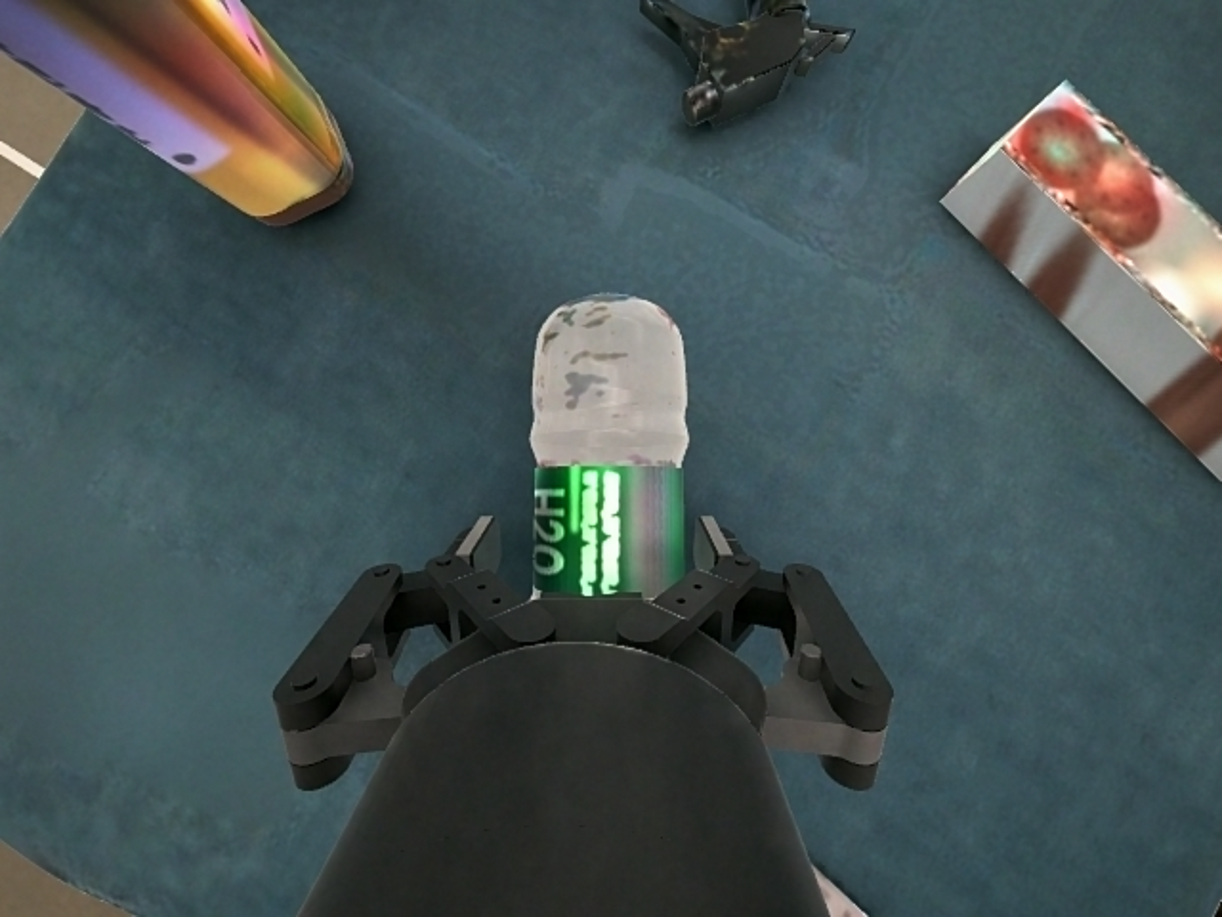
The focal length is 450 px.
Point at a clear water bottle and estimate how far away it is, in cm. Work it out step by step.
Position in the image: (594, 446)
Opposite edges: (533, 447), (686, 447)
Span in the image = 686 - 533 = 153 px
Physical span ≈ 6.1 cm
Distance = focal length · physical span / span in the image = 450 · 6.1 / 153 = 17.9 cm
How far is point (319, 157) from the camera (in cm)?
21.3
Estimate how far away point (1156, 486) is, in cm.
22.6
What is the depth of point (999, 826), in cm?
21.6
